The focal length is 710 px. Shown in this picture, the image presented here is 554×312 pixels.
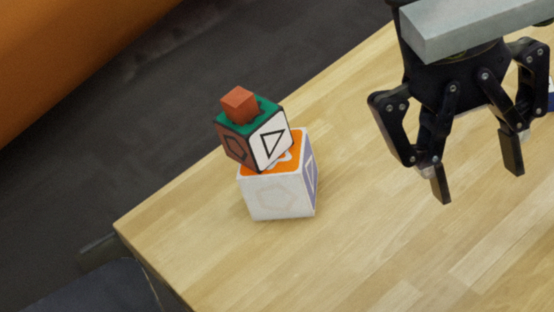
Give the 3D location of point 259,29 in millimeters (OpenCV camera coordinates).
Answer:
(-58, -427, 2409)

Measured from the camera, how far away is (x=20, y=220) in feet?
6.601

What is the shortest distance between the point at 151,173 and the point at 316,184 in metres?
1.288

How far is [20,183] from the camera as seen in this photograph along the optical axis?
6.980ft

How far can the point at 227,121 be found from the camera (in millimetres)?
723

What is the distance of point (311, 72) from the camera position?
2175mm

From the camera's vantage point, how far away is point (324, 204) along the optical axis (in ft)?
2.558

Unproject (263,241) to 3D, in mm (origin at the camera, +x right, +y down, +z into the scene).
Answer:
(-14, 91, 764)

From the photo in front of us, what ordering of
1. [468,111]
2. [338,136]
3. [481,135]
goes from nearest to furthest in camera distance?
[468,111]
[481,135]
[338,136]

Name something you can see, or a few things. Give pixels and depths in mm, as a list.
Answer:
- multicoloured puzzle cube (255,151): 716 mm
- large puzzle cube (269,187): 744 mm
- red cube (241,106): 699 mm

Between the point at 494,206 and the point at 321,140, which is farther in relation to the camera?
the point at 321,140

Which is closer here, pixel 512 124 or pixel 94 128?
pixel 512 124

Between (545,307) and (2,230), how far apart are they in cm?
170.0

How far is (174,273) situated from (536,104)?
411 mm

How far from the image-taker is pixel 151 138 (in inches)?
83.96

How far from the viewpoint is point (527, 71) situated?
0.559 meters

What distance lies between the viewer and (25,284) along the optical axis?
6.012 ft

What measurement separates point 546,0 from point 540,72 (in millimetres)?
126
